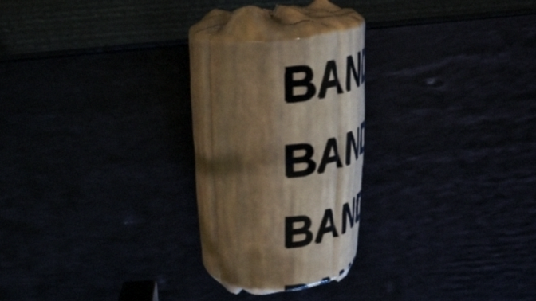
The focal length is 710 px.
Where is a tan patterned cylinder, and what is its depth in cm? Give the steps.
Pixel: (295, 184)
Endpoints: (276, 4), (286, 291)
Apparent size = √((286 - 276)² + (291 - 4)²) = 287 px
True size ≈ 8.0 cm
Distance = focal length × true size / apparent size = 710 × 8.0 / 287 = 19.8 cm
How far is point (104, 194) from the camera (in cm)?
24.4
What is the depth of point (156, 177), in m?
0.243
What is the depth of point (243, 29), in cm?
18.2
